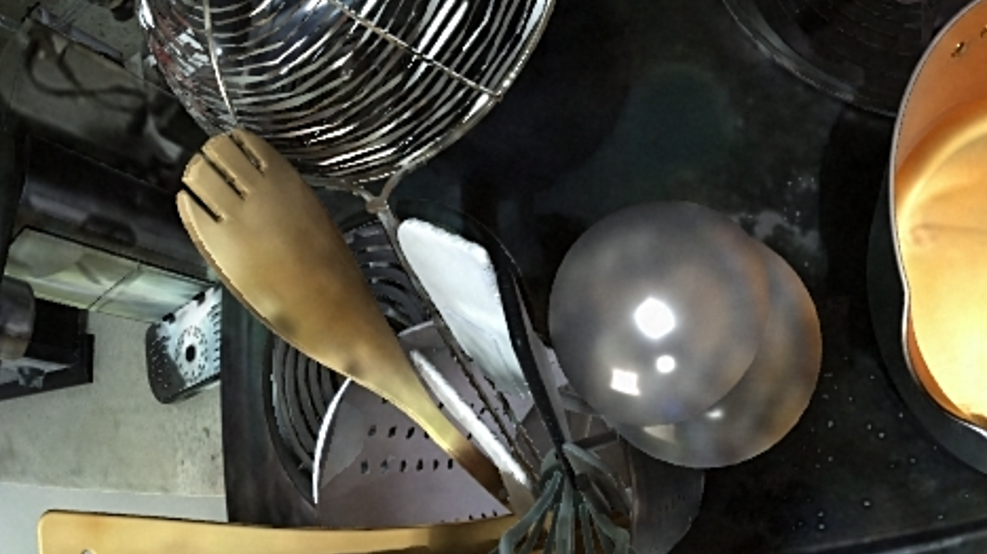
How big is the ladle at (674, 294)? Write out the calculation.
Physical size ≈ 5.9 cm
Endpoints: (577, 392), (741, 227)
Size in the image = √((741 − 577)² + (392 − 227)²) = 233 px
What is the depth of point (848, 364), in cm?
33.8
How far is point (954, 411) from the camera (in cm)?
19.6
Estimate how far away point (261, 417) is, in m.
0.466
